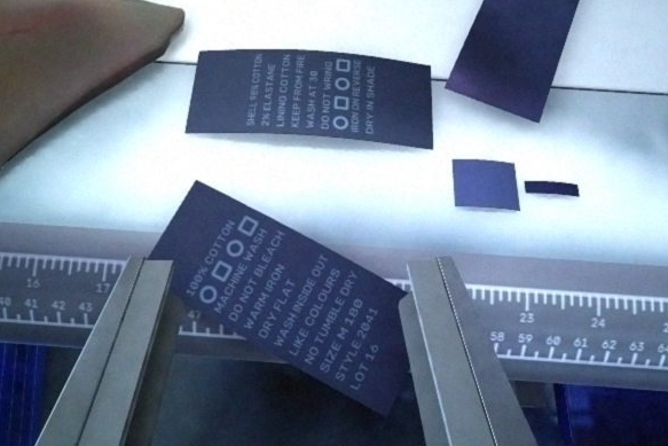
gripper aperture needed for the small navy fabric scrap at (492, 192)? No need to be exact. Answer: I'd estimate 1 inch.
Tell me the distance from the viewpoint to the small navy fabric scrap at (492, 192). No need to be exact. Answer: About 7 inches from the camera.
